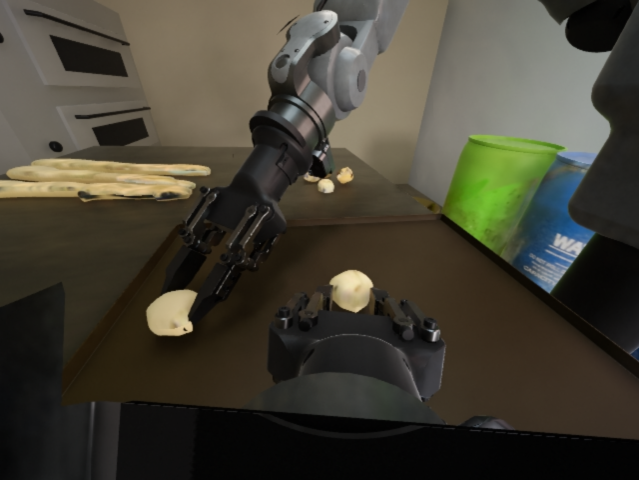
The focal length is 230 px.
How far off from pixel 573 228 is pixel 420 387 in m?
1.42

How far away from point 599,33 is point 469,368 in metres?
0.55

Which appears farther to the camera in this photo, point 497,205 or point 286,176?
point 497,205

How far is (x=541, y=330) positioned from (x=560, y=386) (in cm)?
6.0

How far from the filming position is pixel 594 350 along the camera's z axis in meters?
0.20

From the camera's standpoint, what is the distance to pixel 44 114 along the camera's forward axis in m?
1.24

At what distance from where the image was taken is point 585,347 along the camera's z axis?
0.20m

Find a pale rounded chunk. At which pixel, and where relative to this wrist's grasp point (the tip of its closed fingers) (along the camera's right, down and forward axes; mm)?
(344, 288), offset (-9, -5, -27)

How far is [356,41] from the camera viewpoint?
10.30 inches

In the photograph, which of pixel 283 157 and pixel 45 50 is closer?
pixel 283 157

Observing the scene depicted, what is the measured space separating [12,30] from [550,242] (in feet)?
8.77

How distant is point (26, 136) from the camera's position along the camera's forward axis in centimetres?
114.5

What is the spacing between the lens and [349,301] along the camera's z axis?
20.6 cm

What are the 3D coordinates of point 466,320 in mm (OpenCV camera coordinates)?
(155, 83, 229)

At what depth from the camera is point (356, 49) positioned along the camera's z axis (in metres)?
0.26

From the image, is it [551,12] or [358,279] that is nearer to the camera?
[358,279]

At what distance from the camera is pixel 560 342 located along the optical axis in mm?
206

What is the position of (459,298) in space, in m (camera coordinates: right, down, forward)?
(0.164, 0.066, 0.254)
